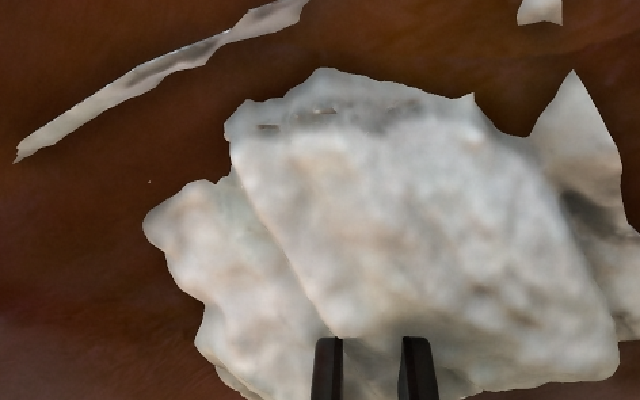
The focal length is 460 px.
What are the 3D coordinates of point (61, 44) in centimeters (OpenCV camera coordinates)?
(-5.4, -3.3, 10.1)

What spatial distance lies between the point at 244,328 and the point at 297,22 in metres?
0.078

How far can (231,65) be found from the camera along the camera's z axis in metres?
0.100

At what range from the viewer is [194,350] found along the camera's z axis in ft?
0.508

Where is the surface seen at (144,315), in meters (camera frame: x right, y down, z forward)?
(-0.054, 0.036, 0.147)

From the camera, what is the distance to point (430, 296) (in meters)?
0.094

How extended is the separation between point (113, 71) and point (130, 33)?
10mm

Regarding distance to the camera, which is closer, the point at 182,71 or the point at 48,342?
the point at 182,71

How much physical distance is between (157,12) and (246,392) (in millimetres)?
119

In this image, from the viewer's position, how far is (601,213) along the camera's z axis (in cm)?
10.5

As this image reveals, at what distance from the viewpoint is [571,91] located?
3.70 inches

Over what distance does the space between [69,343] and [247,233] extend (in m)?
0.083

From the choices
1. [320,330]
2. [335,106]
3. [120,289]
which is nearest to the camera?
[335,106]

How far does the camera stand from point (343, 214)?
90 mm

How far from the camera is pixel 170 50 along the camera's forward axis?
0.326 feet

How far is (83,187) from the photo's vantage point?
0.121 m

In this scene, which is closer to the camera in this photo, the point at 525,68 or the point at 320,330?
the point at 525,68
